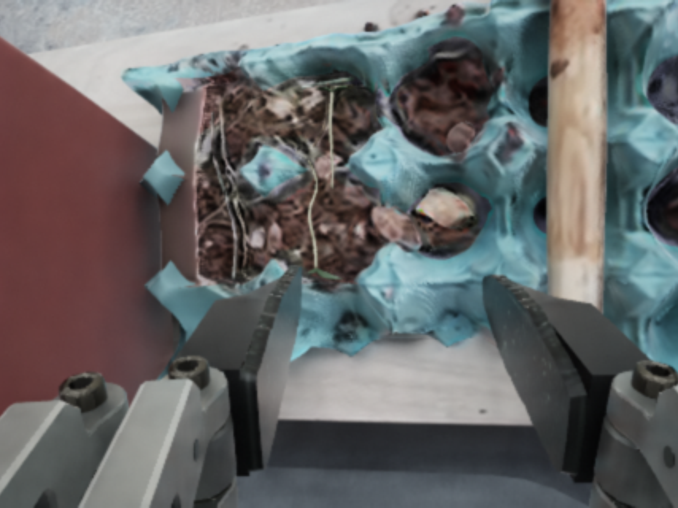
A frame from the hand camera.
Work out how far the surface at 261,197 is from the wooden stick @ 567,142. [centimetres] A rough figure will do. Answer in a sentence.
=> The 3D distance between the surface at 261,197 and the wooden stick @ 567,142 comes to 12 cm.
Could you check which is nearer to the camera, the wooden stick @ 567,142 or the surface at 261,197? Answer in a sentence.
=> From the camera's viewpoint, the closer of the wooden stick @ 567,142 and the surface at 261,197 is the wooden stick @ 567,142.
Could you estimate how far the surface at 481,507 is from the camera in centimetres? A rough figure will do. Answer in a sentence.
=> The depth of the surface at 481,507 is 47 cm.
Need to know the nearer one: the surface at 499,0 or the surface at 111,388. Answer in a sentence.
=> Checking the surface at 499,0 against the surface at 111,388, the one with less depth is the surface at 111,388.
